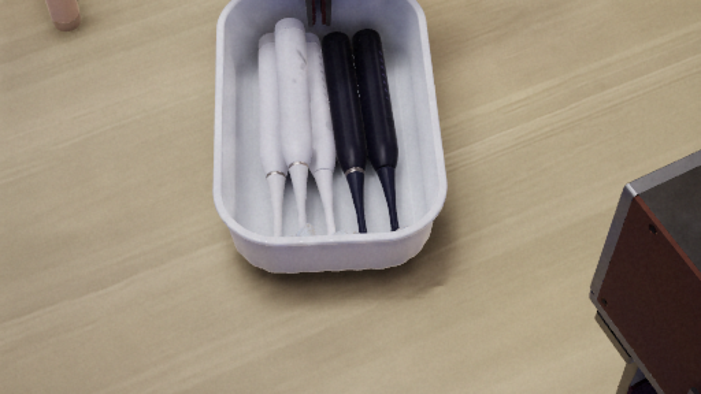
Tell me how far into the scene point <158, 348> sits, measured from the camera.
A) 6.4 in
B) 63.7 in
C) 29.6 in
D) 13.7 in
C
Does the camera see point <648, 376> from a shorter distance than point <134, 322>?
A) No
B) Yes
B
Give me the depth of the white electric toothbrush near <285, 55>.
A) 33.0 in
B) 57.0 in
A
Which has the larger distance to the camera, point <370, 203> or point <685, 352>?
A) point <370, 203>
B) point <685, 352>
A
